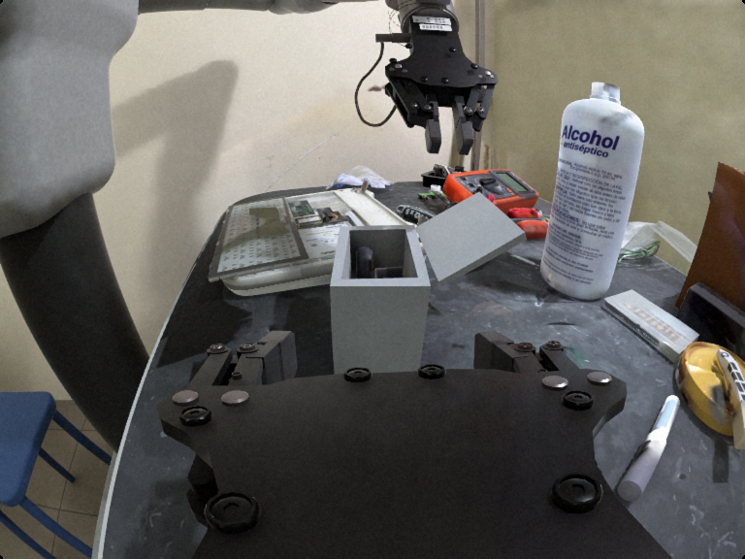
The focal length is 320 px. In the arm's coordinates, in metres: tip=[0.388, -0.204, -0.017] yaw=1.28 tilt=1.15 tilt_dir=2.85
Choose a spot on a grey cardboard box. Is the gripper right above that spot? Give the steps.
Grey cardboard box: pixel (388, 337)
Spot straight below the gripper: (382, 445)
Offset right in the image ≈ 0.004 m
Offset up in the image ≈ 0.050 m
Image right, in the arm's axes = (cos(yaw), sin(yaw)) = (cos(1.28), sin(1.28)) = (0.287, 0.958)
Image up, in the arm's axes = (-sin(yaw), cos(yaw)) = (-0.958, 0.287)
Move = offset right · image right + offset up · image up = 0.004 · (0.287, 0.958) + 0.050 · (-0.958, 0.287) = (-0.047, 0.018) m
Goal = tip + move = (0.388, -0.204) + (-0.047, 0.018) = (0.341, -0.186) m
Distance to move = √((-0.047)² + 0.018²) = 0.050 m
Lined up (within 0.02 m)? 0.050 ≥ 0.02, so no
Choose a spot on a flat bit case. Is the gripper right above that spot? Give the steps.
Flat bit case: pixel (629, 305)
Spot straight below the gripper: (382, 445)
Offset right in the image ≈ 0.251 m
Offset up in the image ≈ 0.111 m
Image right, in the arm's axes = (cos(yaw), sin(yaw)) = (cos(1.28), sin(1.28)) = (0.287, 0.958)
Image up, in the arm's axes = (-sin(yaw), cos(yaw)) = (-0.958, 0.287)
Move = offset right · image right + offset up · image up = 0.251 · (0.287, 0.958) + 0.111 · (-0.958, 0.287) = (-0.034, 0.272) m
Goal = tip + move = (0.388, -0.204) + (-0.034, 0.272) = (0.354, 0.068) m
Distance to move = √((-0.034)² + 0.272²) = 0.274 m
Lined up (within 0.02 m)? 0.274 ≥ 0.02, so no
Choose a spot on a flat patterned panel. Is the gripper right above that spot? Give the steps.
Flat patterned panel: pixel (277, 240)
Spot straight below the gripper: (382, 445)
Offset right in the image ≈ -0.106 m
Offset up in the image ≈ 0.214 m
Image right, in the arm's axes = (cos(yaw), sin(yaw)) = (cos(1.28), sin(1.28)) = (0.287, 0.958)
Image up, in the arm's axes = (-sin(yaw), cos(yaw)) = (-0.958, 0.287)
Move = offset right · image right + offset up · image up = -0.106 · (0.287, 0.958) + 0.214 · (-0.958, 0.287) = (-0.235, -0.040) m
Goal = tip + move = (0.388, -0.204) + (-0.235, -0.040) = (0.153, -0.244) m
Distance to move = √((-0.235)² + (-0.040)²) = 0.238 m
Lined up (within 0.02 m)? 0.238 ≥ 0.02, so no
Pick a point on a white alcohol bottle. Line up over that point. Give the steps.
White alcohol bottle: pixel (600, 221)
Spot straight below the gripper: (382, 445)
Offset right in the image ≈ 0.201 m
Offset up in the image ≈ 0.138 m
Image right, in the arm's axes = (cos(yaw), sin(yaw)) = (cos(1.28), sin(1.28)) = (0.287, 0.958)
Image up, in the arm's axes = (-sin(yaw), cos(yaw)) = (-0.958, 0.287)
Move = offset right · image right + offset up · image up = 0.201 · (0.287, 0.958) + 0.138 · (-0.958, 0.287) = (-0.075, 0.232) m
Goal = tip + move = (0.388, -0.204) + (-0.075, 0.232) = (0.313, 0.028) m
Distance to move = √((-0.075)² + 0.232²) = 0.244 m
Already lined up (within 0.02 m)? 0.244 ≥ 0.02, so no
